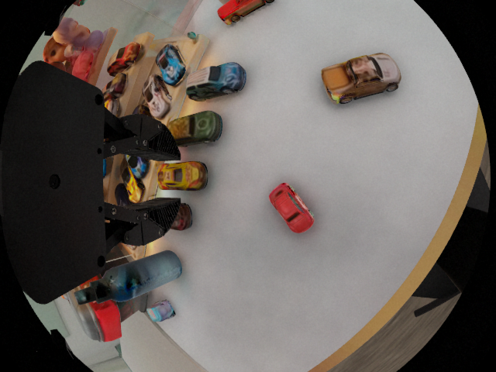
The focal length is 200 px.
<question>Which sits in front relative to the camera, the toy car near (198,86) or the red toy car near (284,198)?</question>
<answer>The red toy car</answer>
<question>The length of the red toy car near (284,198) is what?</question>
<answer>4.1 centimeters</answer>
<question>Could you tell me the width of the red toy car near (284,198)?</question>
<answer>2.0 centimeters</answer>
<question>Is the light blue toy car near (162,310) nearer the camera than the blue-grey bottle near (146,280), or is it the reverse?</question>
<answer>The blue-grey bottle</answer>
